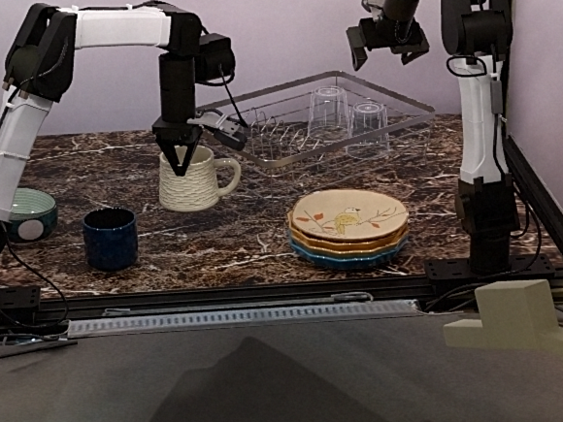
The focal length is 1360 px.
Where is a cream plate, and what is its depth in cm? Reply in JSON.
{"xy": [326, 216], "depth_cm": 226.8}
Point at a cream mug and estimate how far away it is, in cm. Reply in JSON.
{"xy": [198, 193], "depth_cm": 226.9}
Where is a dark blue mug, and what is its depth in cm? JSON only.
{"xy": [102, 245], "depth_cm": 217.0}
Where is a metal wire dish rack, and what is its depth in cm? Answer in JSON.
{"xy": [423, 117], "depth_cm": 251.1}
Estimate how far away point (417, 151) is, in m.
2.644
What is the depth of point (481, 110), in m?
2.049
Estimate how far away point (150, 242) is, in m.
2.303
